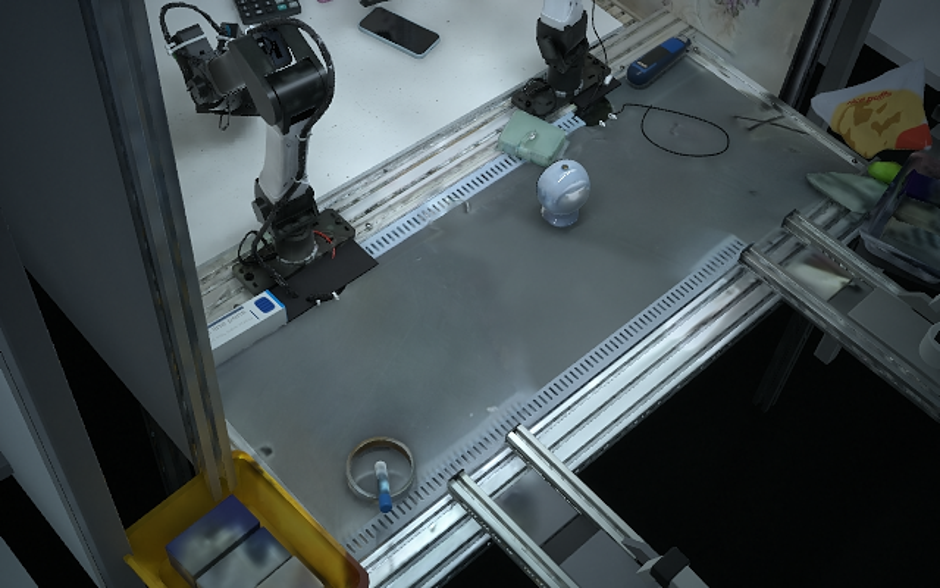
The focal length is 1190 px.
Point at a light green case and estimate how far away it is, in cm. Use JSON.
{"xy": [542, 149], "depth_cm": 203.6}
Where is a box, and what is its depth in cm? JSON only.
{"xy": [232, 521], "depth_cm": 155.3}
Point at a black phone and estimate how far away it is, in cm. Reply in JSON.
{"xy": [410, 37], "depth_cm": 221.3}
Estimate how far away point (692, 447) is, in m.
2.612
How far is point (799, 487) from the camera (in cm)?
256.9
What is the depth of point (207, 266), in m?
1.899
